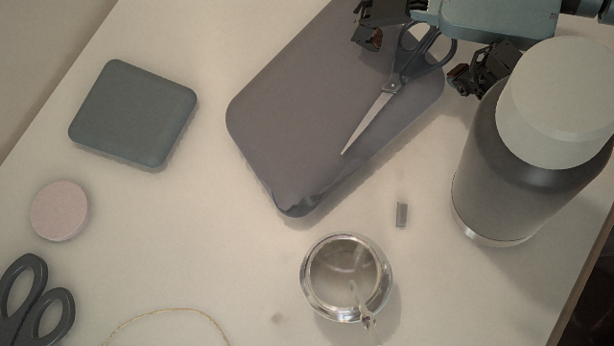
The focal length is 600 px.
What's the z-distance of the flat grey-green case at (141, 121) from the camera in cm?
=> 64.9 cm
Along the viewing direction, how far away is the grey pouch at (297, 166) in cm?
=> 58.0 cm
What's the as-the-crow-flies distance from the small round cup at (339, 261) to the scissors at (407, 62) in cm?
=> 20.6 cm
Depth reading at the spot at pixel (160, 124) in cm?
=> 64.5 cm
